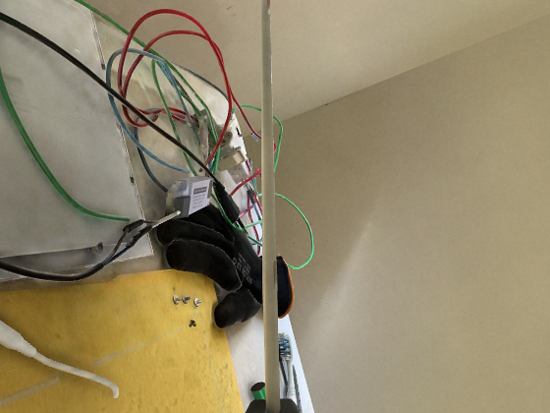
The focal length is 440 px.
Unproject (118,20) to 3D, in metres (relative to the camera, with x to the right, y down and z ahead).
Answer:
(-0.220, -0.261, 0.602)

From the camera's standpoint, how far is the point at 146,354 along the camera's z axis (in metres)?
0.314

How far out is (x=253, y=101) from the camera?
1.037 metres

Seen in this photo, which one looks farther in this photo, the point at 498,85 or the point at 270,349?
the point at 498,85

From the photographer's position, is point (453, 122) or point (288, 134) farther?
point (288, 134)

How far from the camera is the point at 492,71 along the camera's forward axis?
1.055 metres

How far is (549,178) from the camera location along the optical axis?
100.2 cm

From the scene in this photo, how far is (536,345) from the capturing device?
3.254 feet

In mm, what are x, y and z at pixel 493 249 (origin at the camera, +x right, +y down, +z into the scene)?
(491, 96, 1032)

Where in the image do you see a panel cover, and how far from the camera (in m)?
(274, 407), 0.092 m

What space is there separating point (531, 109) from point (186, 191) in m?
0.934

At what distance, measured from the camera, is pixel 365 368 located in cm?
111.4

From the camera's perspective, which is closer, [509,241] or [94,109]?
[94,109]

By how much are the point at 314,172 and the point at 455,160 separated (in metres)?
0.341

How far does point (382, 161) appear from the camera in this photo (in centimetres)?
113.1

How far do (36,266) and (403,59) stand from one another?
979 millimetres

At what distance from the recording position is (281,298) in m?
0.525

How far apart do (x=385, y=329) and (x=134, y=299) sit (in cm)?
89.9
